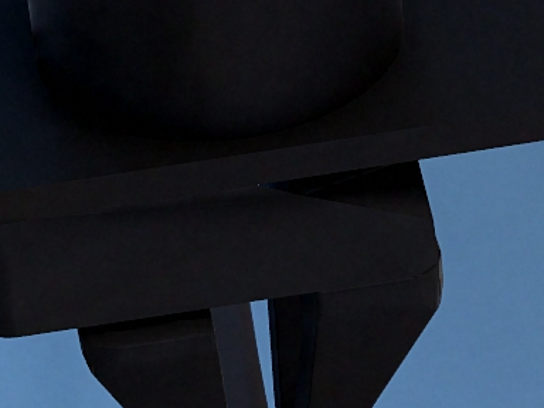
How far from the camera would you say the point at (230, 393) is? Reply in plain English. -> Approximately 0.588 metres.
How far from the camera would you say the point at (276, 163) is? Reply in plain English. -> Approximately 0.477 metres.
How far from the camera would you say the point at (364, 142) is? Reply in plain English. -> Approximately 0.478 metres.
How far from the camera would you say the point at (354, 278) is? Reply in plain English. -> Approximately 0.492 metres.
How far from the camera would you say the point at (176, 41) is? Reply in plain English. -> Approximately 0.469 metres.
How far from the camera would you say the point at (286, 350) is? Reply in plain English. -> Approximately 0.551 metres.
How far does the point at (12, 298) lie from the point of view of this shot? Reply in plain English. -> Its depth is about 0.484 metres.
